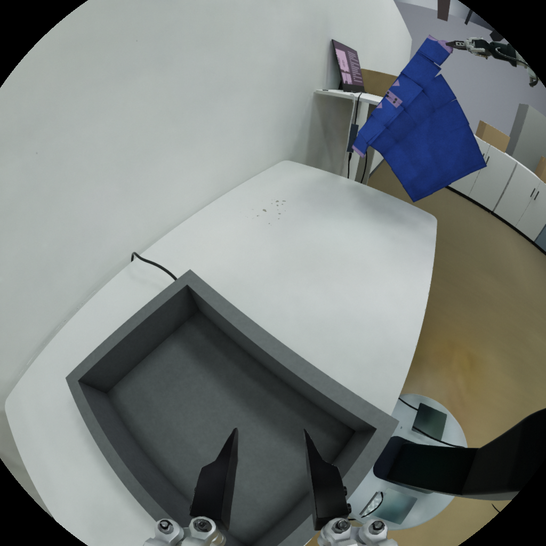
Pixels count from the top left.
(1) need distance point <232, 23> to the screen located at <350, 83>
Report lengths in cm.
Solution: 72.4
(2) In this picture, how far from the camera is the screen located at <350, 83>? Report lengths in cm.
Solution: 77.7
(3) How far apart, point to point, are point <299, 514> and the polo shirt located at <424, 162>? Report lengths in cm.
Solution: 88.0
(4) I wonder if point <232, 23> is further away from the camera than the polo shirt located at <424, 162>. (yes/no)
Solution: no
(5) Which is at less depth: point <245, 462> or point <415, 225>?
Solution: point <245, 462>
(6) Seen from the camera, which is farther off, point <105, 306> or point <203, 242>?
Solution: point <203, 242>
